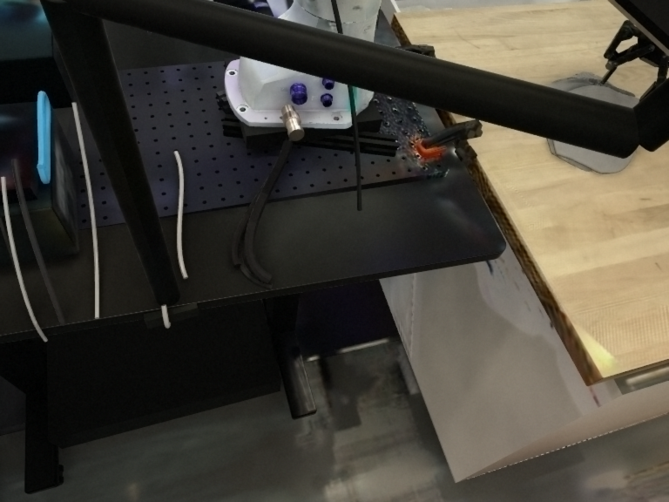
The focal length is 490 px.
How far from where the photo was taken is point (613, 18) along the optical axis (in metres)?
1.14

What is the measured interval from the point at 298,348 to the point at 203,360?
27.9 cm

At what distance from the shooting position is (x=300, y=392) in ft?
4.47

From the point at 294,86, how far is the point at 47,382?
3.286 feet

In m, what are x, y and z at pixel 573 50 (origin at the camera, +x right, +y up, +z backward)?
(0.507, 0.424, -1.047)

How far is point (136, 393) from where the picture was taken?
1216 millimetres

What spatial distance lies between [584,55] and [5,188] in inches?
42.34

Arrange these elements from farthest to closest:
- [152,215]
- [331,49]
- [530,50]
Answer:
1. [530,50]
2. [152,215]
3. [331,49]

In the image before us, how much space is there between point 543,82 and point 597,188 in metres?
0.27

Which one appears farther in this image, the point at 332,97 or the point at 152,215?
the point at 332,97

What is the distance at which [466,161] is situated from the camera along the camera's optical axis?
840mm

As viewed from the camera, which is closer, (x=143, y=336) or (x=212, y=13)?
(x=212, y=13)

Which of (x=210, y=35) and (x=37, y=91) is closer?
(x=210, y=35)

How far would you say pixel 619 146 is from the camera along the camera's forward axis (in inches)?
9.11

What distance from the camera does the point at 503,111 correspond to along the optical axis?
0.778 ft

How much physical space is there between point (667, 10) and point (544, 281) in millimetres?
582

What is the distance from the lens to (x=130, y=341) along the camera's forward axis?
4.214ft

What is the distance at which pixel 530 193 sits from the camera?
811mm

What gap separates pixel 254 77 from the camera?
0.67 metres

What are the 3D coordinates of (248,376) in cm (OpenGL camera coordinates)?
(-22.1, -32.2, -127.3)

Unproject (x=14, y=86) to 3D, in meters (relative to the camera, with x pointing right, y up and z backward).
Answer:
(-0.443, 0.227, -0.684)

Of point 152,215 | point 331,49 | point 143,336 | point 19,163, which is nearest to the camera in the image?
point 331,49

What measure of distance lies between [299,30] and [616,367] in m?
0.63
